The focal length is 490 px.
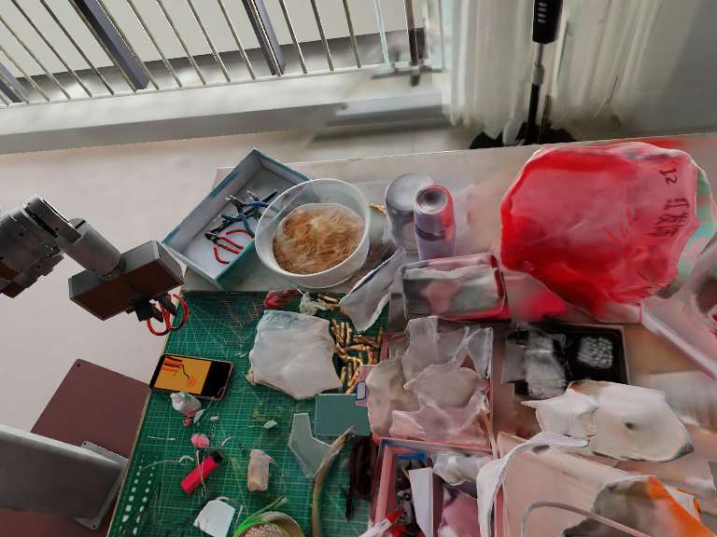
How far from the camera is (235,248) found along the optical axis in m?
1.099

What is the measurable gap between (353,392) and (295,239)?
0.340m

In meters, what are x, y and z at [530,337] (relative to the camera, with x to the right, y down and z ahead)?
(0.292, 0.116, 0.835)

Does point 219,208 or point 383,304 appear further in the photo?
point 219,208

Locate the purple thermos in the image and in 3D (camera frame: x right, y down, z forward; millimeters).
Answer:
[440,241], at (134, -44, 808)

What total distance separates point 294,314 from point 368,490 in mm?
352

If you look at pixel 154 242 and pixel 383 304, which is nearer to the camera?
pixel 154 242

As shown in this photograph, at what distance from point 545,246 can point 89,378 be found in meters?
1.369

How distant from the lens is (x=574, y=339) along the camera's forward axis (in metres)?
0.830

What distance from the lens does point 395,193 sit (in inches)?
35.99

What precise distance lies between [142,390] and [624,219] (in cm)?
132.4

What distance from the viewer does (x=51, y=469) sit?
1.114 meters

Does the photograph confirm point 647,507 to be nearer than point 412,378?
Yes

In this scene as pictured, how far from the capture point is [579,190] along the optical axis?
0.849 metres

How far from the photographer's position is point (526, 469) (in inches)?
30.08

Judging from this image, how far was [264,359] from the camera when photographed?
908 millimetres

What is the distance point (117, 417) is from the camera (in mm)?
1420

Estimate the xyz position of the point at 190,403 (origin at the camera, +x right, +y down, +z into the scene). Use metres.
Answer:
(-0.303, 0.244, 0.891)
